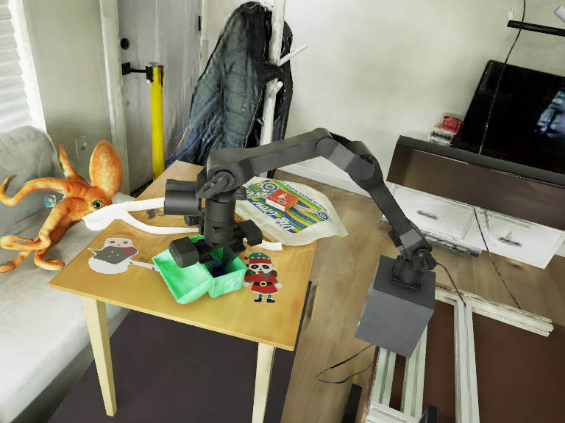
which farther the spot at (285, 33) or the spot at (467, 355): The spot at (285, 33).
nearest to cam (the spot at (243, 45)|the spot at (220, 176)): The spot at (220, 176).
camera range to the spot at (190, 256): 74.6 centimeters.
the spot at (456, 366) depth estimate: 100.2 centimeters.
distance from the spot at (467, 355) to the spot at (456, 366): 4.6 centimeters.
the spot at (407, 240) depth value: 84.0 centimeters.
